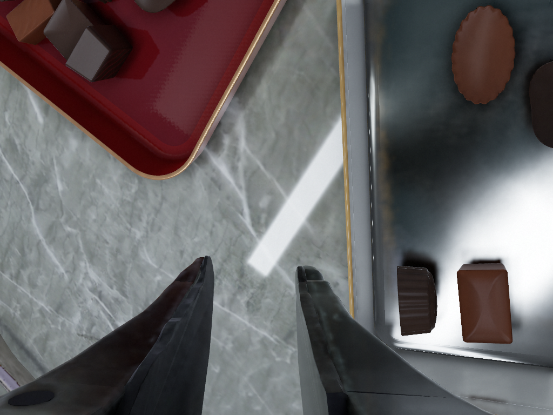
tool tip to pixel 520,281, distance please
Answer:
16.8 cm
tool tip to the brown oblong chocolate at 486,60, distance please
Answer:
14.3 cm
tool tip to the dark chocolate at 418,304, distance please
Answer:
14.0 cm
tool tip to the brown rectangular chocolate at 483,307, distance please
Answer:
15.6 cm
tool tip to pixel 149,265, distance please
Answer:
21.2 cm
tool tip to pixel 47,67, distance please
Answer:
24.5 cm
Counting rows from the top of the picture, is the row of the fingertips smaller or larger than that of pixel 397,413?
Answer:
smaller
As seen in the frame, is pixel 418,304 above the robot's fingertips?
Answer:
no
